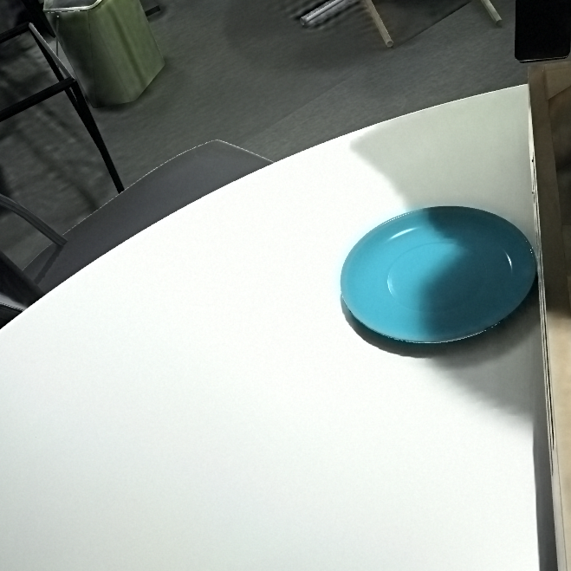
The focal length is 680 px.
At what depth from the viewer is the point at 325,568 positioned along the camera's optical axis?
0.267 m

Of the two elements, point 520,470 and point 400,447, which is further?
point 400,447

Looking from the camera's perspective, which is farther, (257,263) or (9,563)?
(257,263)

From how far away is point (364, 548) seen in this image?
26.9cm

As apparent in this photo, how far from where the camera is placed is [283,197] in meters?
0.447

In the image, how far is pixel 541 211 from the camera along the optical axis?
0.987 feet

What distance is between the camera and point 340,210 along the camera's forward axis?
0.422m

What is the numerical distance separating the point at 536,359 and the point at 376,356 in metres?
0.073

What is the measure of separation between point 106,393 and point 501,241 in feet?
0.741

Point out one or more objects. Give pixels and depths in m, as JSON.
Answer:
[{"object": "blue plate", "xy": [464, 262], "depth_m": 0.359}]

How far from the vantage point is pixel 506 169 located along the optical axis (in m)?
0.409

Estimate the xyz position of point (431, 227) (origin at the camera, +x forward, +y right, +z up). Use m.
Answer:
(0.384, 0.082, 0.033)

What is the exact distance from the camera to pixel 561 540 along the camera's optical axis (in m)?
0.218

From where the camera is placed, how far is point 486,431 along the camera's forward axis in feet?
0.956

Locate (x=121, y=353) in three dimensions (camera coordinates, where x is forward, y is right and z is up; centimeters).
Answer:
(38.3, -9.3, -3.9)

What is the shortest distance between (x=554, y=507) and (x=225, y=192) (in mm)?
299

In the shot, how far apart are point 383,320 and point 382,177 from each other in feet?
0.413

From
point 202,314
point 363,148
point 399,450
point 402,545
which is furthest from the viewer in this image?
point 363,148
